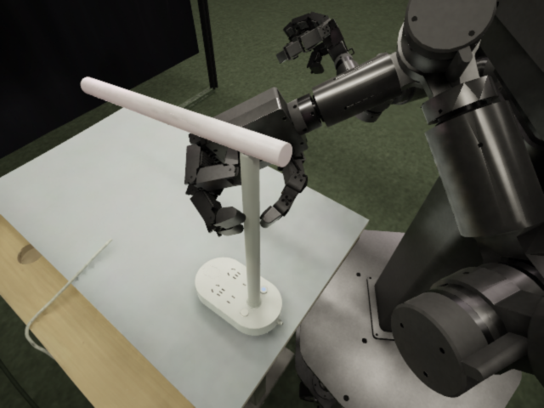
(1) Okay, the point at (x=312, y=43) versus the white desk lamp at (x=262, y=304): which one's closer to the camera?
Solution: The white desk lamp at (x=262, y=304)
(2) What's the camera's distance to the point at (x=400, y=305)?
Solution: 27.4 centimetres
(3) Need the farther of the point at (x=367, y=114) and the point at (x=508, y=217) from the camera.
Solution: The point at (x=367, y=114)
